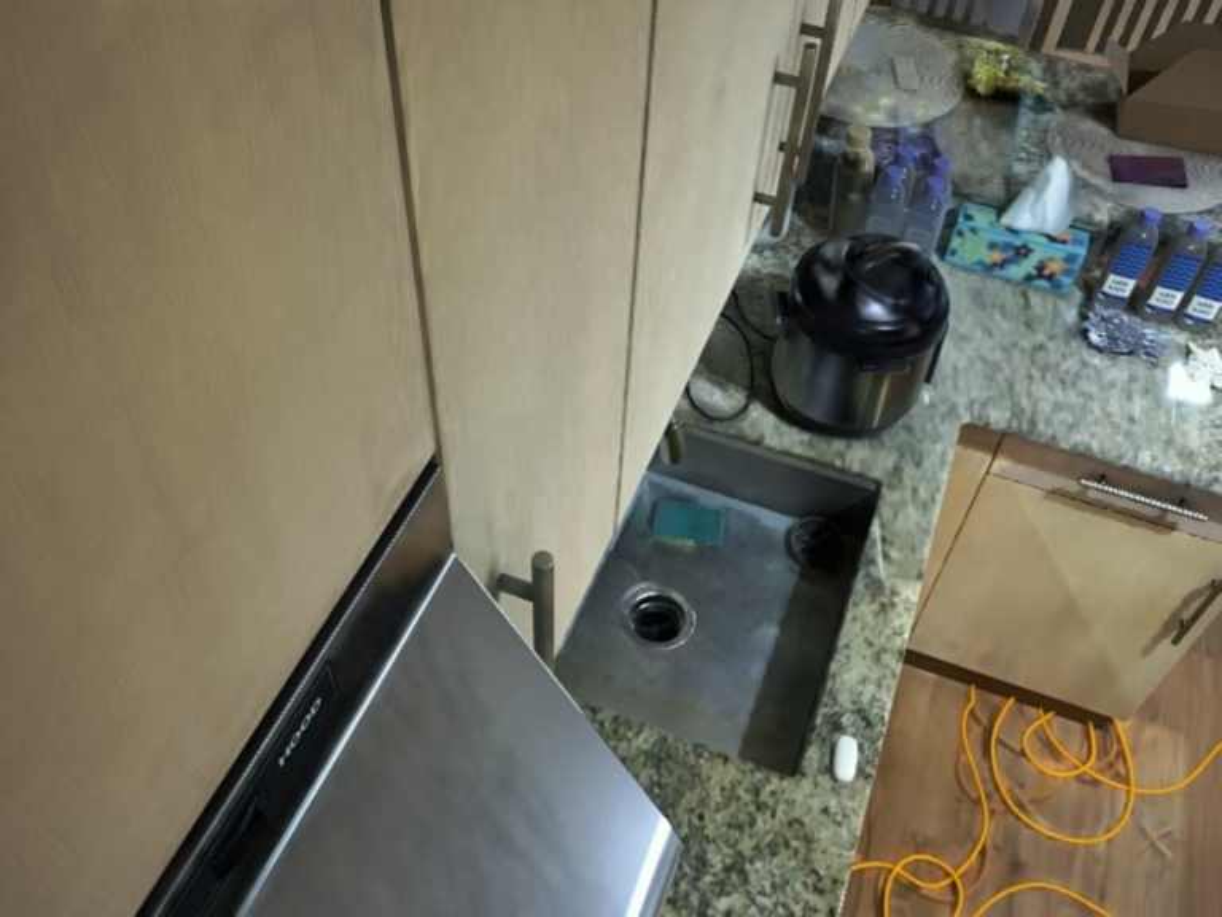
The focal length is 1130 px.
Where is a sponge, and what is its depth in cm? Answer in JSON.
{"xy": [705, 521], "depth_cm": 182.0}
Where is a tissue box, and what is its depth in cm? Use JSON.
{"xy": [1025, 245], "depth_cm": 198.9}
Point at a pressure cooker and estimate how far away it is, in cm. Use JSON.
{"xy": [850, 312], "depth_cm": 162.6}
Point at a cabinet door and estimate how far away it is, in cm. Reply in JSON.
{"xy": [1106, 577], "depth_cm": 202.7}
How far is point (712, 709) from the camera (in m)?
1.627
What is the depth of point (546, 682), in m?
0.512
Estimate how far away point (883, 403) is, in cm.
172.0
